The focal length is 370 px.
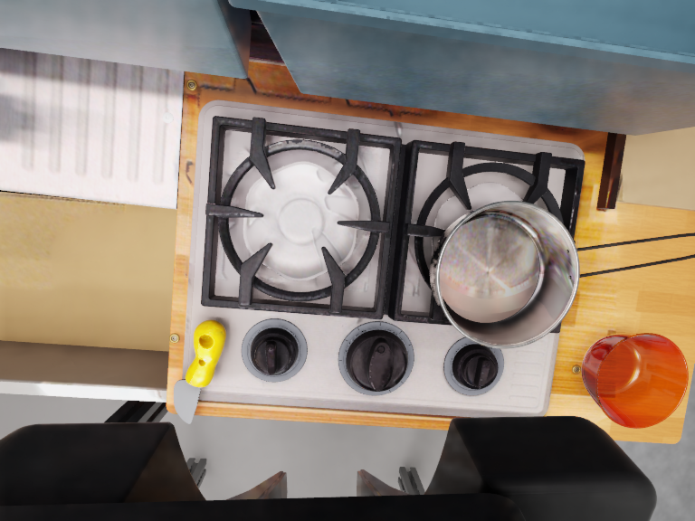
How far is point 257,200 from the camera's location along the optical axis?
27.5 centimetres

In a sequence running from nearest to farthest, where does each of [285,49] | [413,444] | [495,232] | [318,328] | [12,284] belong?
[285,49] < [495,232] < [318,328] < [12,284] < [413,444]

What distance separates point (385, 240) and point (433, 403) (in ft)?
0.475

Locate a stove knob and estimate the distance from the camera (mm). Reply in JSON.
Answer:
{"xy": [473, 361], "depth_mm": 294}

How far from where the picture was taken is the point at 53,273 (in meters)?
0.372

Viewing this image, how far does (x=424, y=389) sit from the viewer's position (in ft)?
1.005

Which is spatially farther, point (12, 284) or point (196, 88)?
point (12, 284)

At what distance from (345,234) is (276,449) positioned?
2.476ft

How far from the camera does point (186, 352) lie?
0.290 metres

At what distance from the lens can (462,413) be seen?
31.3 centimetres

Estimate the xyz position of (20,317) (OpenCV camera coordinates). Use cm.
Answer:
(-33.0, 5.8, 37.3)

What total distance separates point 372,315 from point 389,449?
2.392 ft

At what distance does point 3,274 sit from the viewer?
36.8 cm

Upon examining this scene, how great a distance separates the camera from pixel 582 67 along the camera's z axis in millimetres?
145

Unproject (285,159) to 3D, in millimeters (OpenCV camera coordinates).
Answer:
(-47, -77, 281)

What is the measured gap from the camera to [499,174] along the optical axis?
0.294 m

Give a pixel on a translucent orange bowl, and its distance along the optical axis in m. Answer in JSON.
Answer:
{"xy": [626, 362], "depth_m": 0.321}

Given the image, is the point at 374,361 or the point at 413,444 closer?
the point at 374,361

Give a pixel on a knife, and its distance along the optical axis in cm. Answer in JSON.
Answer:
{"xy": [211, 354], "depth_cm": 27.2}

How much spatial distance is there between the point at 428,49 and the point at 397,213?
0.508 feet
